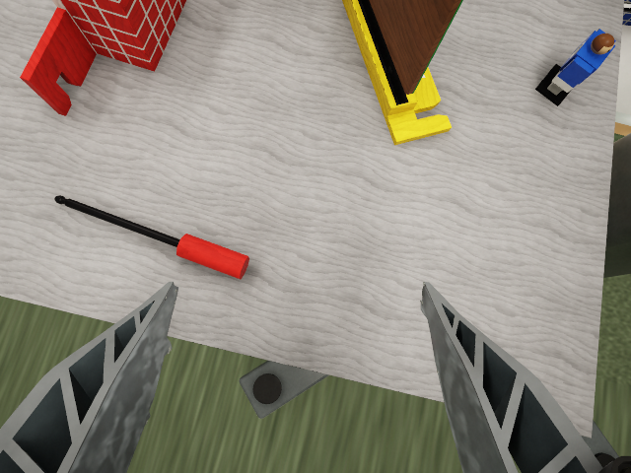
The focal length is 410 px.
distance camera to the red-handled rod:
9 inches.
